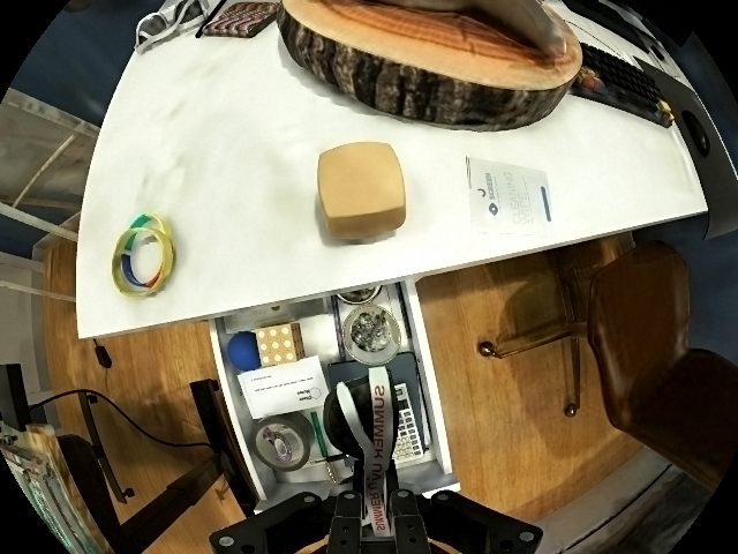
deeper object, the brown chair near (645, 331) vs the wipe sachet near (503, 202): the brown chair
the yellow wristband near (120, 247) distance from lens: 18.3 centimeters
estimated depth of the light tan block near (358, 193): 15.1 centimeters
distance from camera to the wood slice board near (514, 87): 15.9 centimeters
